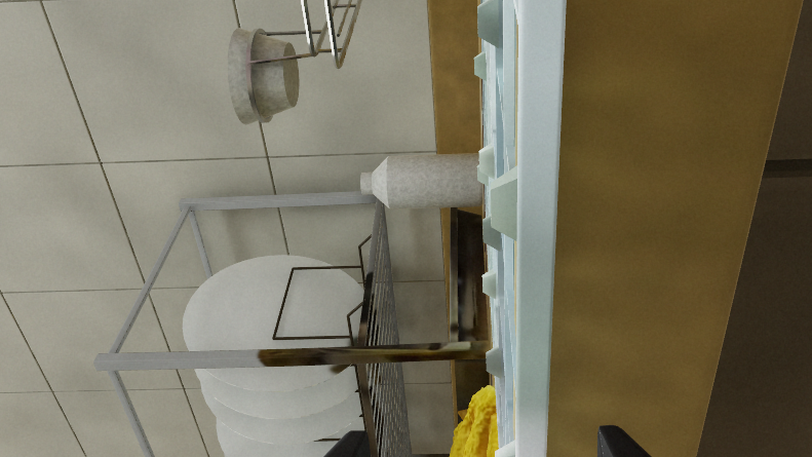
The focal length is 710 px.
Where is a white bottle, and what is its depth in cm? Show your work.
Pixel: (400, 177)
Endpoints: (426, 155), (427, 208)
Apparent size = √((427 − 426)² + (208 − 155)²) = 53 px
Physical size ≈ 5.6 cm
Depth = focal length × physical size / apparent size = 710 × 5.6 / 53 = 75.0 cm
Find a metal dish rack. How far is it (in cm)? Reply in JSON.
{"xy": [437, 349], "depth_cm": 62.0}
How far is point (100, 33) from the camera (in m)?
0.76
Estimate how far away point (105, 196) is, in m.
0.87
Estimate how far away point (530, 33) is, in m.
0.09
